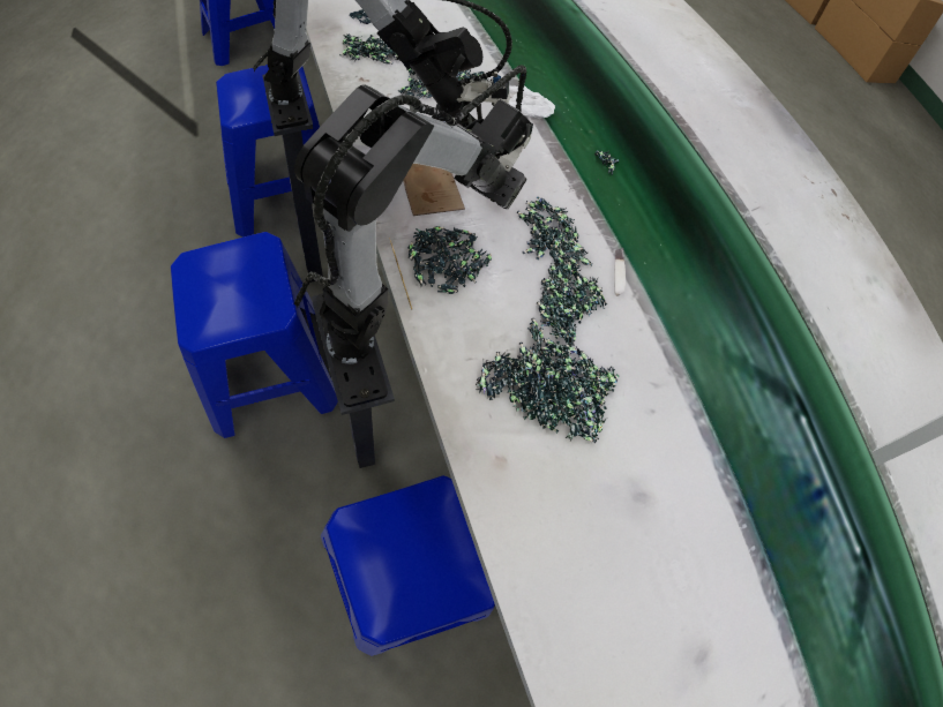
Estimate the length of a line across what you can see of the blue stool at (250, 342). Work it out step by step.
Real span ~ 40.9 cm
Opposite edges: (224, 242), (265, 400)
Apparent span = sqrt((265 - 224)**2 + (400 - 242)**2) = 163 px
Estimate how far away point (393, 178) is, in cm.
56.6
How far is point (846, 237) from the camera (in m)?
1.112
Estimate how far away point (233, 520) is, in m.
1.431
